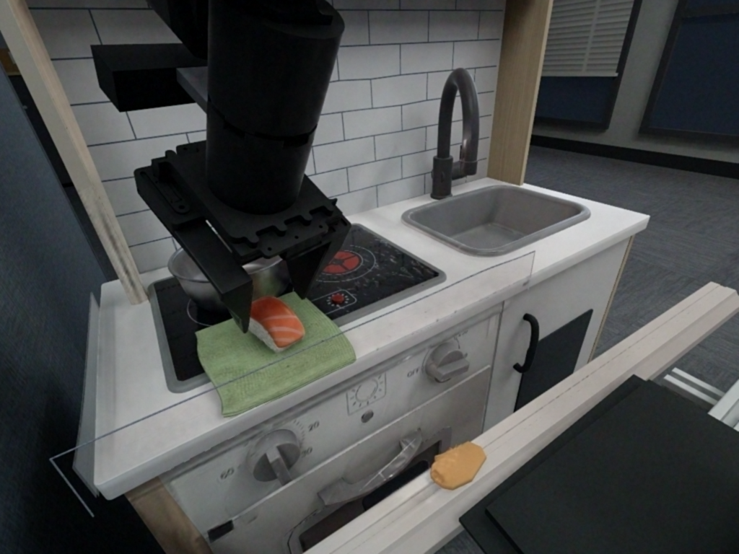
**Question:** How far back from the lens is the oven knob at (278,453)?
**Answer:** It's about 10.9 inches away.

**Question:** What distance separates the point at (422,247) from the camera?
**Answer:** It's roughly 18.2 inches from the lens.

**Question:** depth of the point at (413,68)
**Answer:** It's about 20.7 inches away.

**Question:** 2 inches: is the point at (294,34) farther than that from the camera?
**Answer:** Yes

**Question:** The oven knob at (278,453) from the point at (230,299), distance?
**Answer:** 5.2 inches

**Question:** Please report the distance between the lens and the point at (260,242).
**Answer:** The camera is 8.5 inches from the point at (260,242).

**Question:** What's the camera depth reading for the point at (230,299)?
**Answer:** The depth is 8.7 inches.

